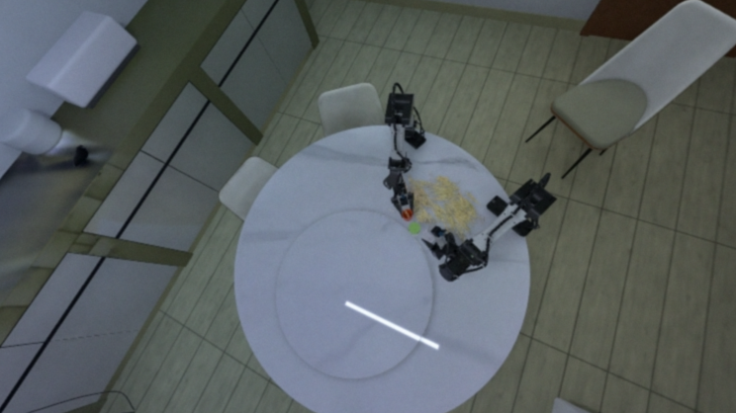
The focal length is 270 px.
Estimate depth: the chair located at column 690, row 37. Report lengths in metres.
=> 1.29
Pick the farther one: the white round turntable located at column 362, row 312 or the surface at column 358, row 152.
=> surface at column 358, row 152
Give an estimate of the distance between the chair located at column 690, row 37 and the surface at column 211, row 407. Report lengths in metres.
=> 3.47
